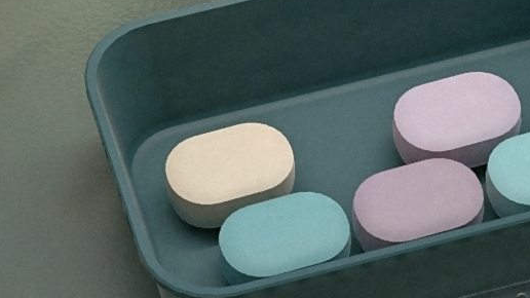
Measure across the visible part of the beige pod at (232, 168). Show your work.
Actual size ~ 5.9 cm
Edge pixels: (169, 198), (288, 143)
Size in the image = sqrt((288 - 169)**2 + (198 - 143)**2) = 131 px
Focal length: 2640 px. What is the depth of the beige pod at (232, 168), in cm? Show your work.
Distance = focal length * actual size / size in the image = 2640 * 5.9 / 131 = 118.9 cm
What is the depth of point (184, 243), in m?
1.191
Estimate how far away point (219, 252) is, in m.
1.163
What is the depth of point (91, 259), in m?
1.191
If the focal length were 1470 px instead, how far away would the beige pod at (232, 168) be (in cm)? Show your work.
Distance = focal length * actual size / size in the image = 1470 * 5.9 / 131 = 66.2 cm
